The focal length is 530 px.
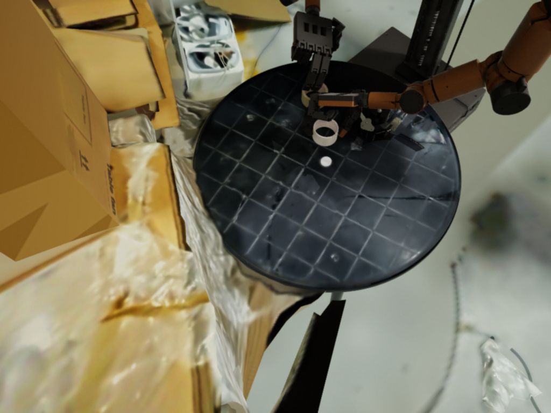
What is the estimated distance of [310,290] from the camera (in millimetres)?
1629

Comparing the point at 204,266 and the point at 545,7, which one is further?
the point at 204,266

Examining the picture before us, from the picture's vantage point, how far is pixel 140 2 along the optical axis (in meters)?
1.963

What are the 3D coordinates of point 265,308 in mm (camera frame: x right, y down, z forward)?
(-32, 313, 1630)

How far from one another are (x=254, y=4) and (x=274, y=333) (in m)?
2.078

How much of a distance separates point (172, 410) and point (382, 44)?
6.110 ft

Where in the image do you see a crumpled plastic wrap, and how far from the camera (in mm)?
[511, 385], 2100 mm

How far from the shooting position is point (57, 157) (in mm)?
1125

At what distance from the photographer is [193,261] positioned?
1.392 m

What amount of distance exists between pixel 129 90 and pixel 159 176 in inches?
13.47

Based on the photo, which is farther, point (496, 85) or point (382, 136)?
point (382, 136)

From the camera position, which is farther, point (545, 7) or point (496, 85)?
point (496, 85)

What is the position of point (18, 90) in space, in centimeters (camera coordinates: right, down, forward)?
(-49.9, -22.6, 103.1)

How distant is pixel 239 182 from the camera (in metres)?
1.782

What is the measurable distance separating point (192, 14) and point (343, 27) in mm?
1401

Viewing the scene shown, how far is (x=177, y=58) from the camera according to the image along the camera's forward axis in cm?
283.6

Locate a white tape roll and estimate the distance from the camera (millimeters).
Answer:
(325, 141), 1774 millimeters

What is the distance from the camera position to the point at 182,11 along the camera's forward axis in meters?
2.918

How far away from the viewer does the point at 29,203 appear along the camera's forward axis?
1192 millimetres
